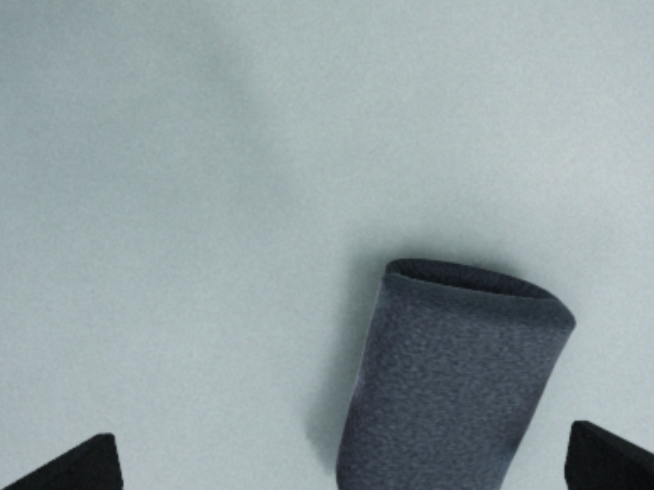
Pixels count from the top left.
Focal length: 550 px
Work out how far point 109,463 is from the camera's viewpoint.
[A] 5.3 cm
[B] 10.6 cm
B
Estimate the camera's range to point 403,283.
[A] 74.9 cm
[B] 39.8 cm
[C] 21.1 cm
C
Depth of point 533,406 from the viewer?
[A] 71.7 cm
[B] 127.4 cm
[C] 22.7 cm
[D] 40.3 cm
C
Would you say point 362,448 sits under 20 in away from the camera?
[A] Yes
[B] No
A
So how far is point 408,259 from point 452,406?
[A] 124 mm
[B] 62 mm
B
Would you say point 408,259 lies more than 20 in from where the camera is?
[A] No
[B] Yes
A
